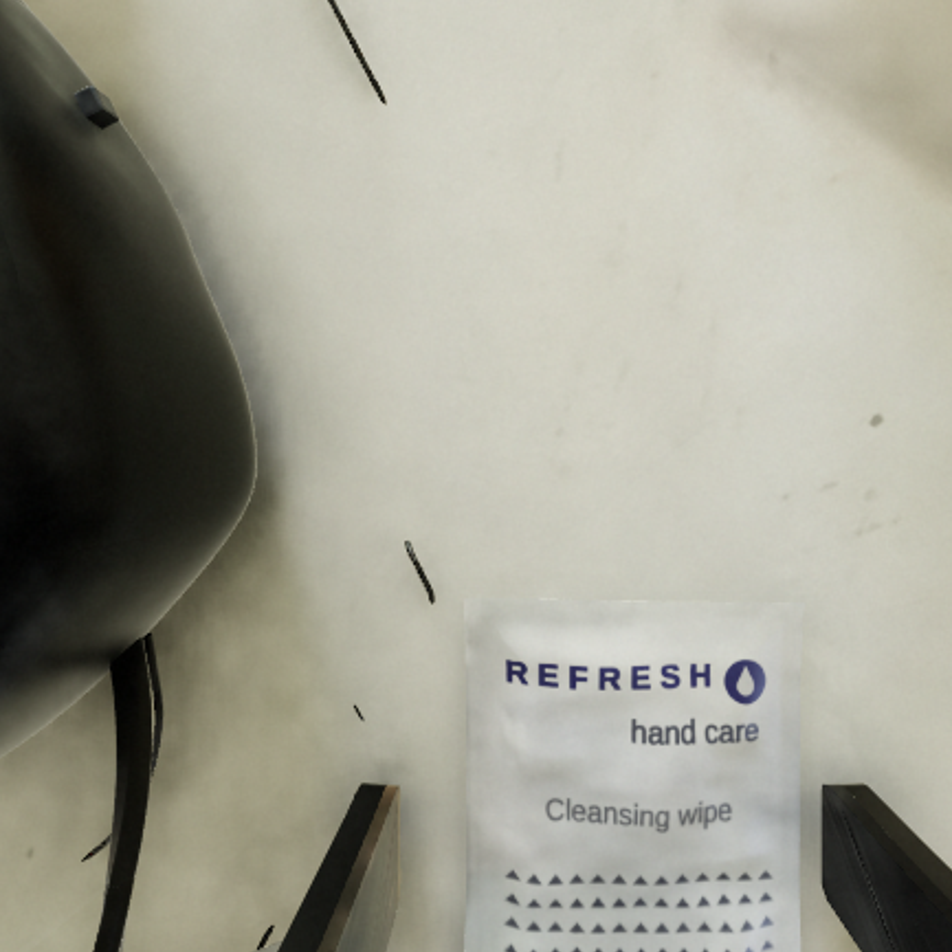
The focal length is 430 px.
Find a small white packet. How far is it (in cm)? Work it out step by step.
Location: (658, 733)
Edge pixels: (466, 813), (800, 813)
Size in pixels = 800 - 466 = 334 px
Actual size ≈ 6.5 cm
Depth = focal length * actual size / size in pixels = 430 * 6.5 / 334 = 8.4 cm
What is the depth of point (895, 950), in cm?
6.3
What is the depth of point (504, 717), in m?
0.084
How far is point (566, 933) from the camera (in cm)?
8.2
